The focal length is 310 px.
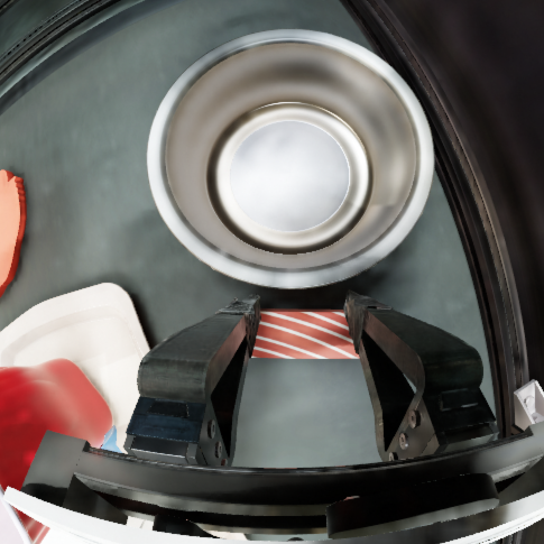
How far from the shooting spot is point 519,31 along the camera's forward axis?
0.071 meters

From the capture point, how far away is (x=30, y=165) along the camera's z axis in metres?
0.172

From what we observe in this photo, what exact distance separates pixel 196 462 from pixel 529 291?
0.191 m

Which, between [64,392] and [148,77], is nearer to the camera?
[64,392]

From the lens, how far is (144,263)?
6.61 inches

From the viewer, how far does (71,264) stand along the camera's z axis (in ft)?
0.560

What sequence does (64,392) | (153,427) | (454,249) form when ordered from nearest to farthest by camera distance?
(153,427), (64,392), (454,249)

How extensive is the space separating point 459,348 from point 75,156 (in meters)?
0.233

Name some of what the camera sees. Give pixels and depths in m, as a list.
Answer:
- metal bowl (314, 149): 0.162 m

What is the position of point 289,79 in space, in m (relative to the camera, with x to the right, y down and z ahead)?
(0.008, -0.103, 0.141)

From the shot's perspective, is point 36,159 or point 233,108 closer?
point 233,108

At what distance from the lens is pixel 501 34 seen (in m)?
0.081

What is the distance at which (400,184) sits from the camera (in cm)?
12.9

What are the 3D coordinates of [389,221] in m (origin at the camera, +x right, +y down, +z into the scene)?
(0.051, -0.023, 0.126)

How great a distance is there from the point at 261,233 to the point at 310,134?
0.064m

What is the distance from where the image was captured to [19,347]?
16.8 cm

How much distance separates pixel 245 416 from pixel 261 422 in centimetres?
1.1

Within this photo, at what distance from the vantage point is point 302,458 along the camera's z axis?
165mm
